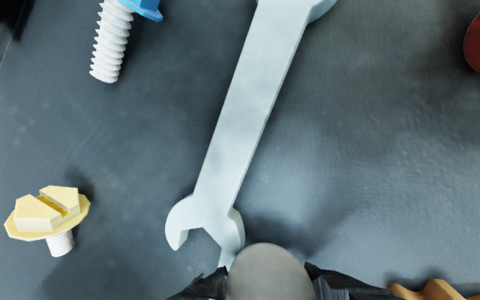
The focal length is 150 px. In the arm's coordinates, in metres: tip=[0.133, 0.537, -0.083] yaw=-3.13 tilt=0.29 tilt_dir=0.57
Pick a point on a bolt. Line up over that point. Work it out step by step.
Bolt: at (39, 211)
Where the gripper would land: (267, 252)
Error right in the image ≈ -0.127 m
Error up in the image ≈ 0.018 m
Image right, in the arm's axes = (cos(yaw), sin(yaw)) = (cos(-3.13), sin(-3.13)) = (-1.000, -0.012)
Image up, in the arm's axes = (-sin(yaw), cos(yaw)) = (0.012, -1.000)
Move = error right × image right + error up × image up = -0.127 × (-1.000, -0.012) + 0.018 × (0.012, -1.000) = (0.127, -0.016) m
New position = tip + move = (0.133, 0.537) + (0.127, -0.016) = (0.260, 0.521) m
Length of the move = √(0.127² + (-0.016)²) = 0.128 m
Lined up before the move (within 0.02 m)? 0.128 ≥ 0.02, so no
